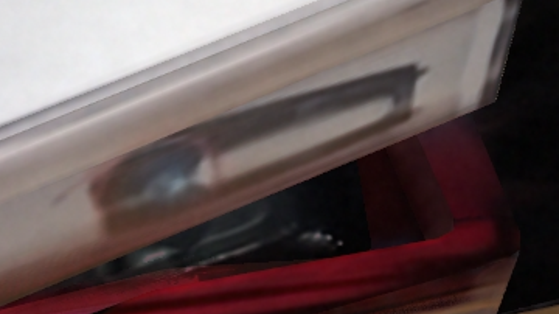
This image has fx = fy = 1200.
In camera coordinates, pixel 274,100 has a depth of 0.334 m.
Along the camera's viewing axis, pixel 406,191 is 0.814 m out.
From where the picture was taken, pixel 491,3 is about 0.339 m away.
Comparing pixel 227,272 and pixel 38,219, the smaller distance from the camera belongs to pixel 38,219.
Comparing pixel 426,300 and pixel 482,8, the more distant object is pixel 426,300.
